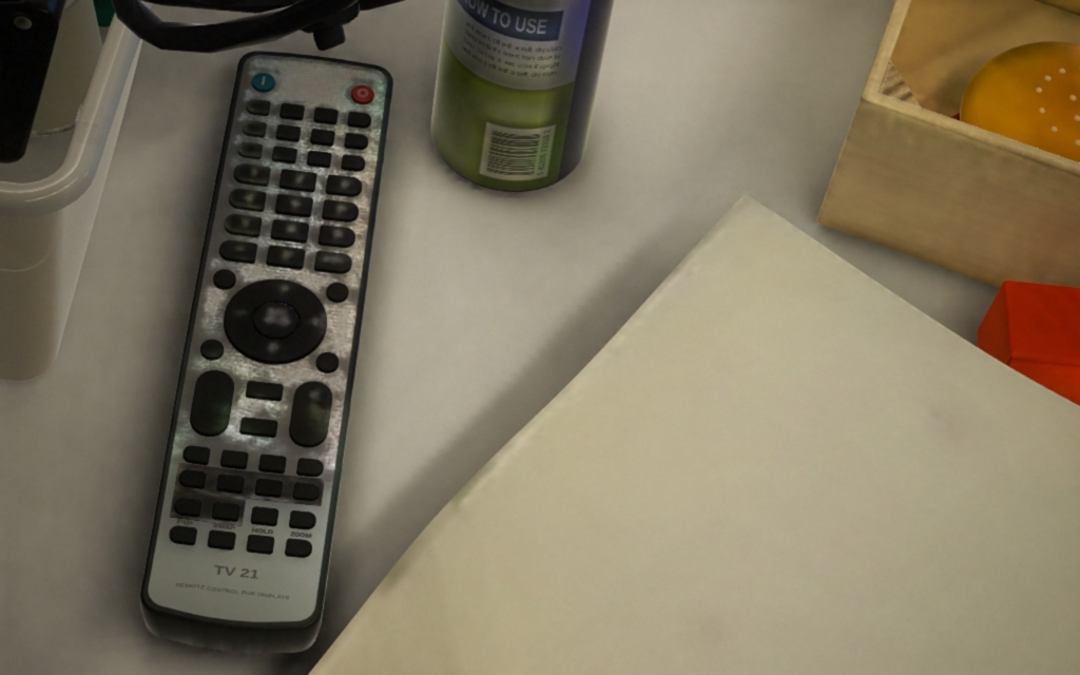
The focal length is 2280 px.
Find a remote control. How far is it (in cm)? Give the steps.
Location: (287, 250)
Edges: (184, 340), (356, 365)
Apparent size = √((356 − 184)² + (365 − 340)²) = 174 px
Physical size ≈ 5.0 cm
Distance = focal length × physical size ÷ apparent size = 2280 × 5.0 ÷ 174 = 65.5 cm
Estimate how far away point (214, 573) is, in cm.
61.3
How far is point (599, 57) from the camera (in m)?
0.696
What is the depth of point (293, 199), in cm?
68.8
